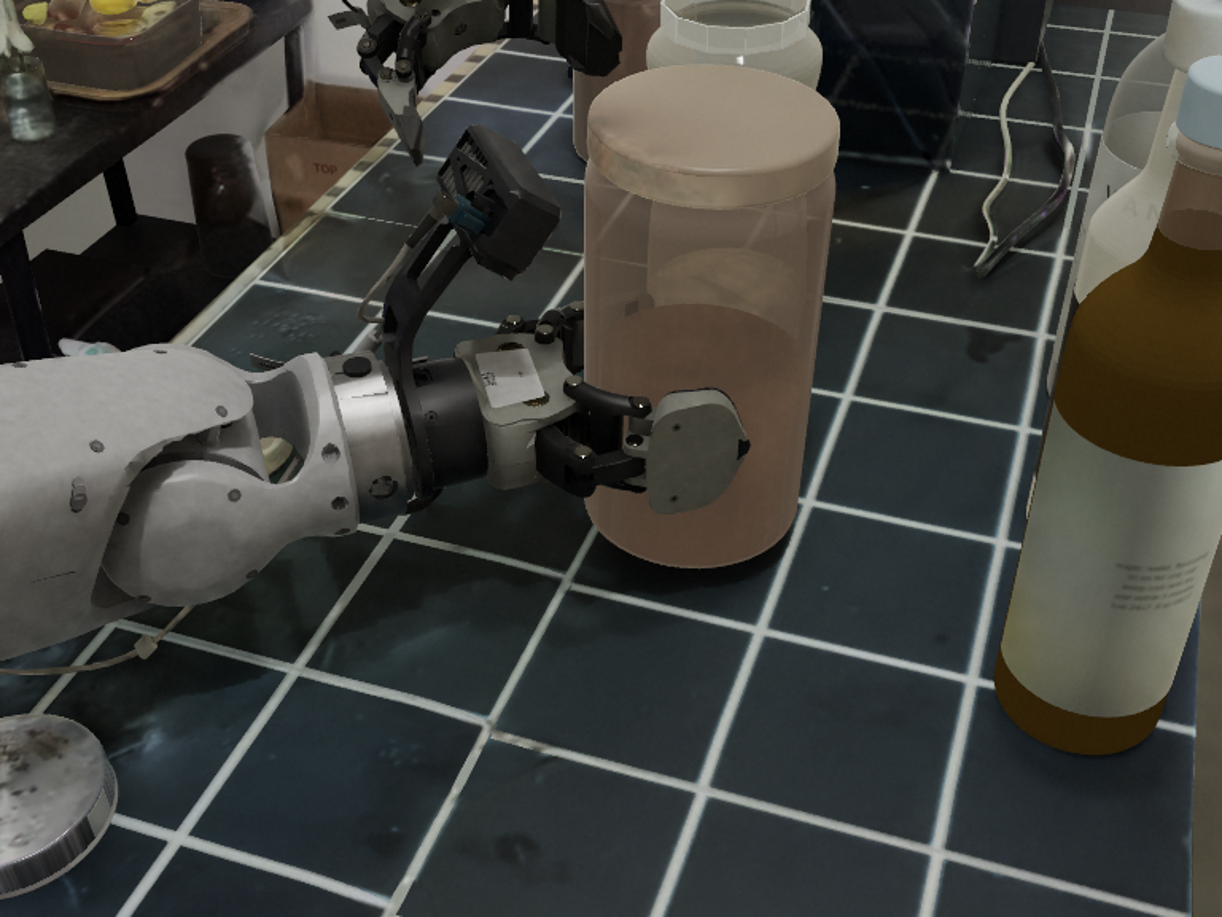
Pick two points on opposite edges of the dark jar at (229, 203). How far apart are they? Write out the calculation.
True size ≈ 12.0 cm
Opposite edges: (194, 211), (263, 197)
Size in the image = √((263 − 194)² + (211 − 197)²) = 70 px
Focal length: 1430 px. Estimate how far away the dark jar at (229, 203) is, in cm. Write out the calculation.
Distance from the camera = focal length × true size ÷ size in the image = 1430 × 12.0 ÷ 70 = 245.1 cm
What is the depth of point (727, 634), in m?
0.68
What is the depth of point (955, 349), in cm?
86.3
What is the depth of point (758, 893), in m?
0.57
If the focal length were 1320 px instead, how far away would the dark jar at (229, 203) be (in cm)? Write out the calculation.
Distance from the camera = focal length × true size ÷ size in the image = 1320 × 12.0 ÷ 70 = 226.3 cm
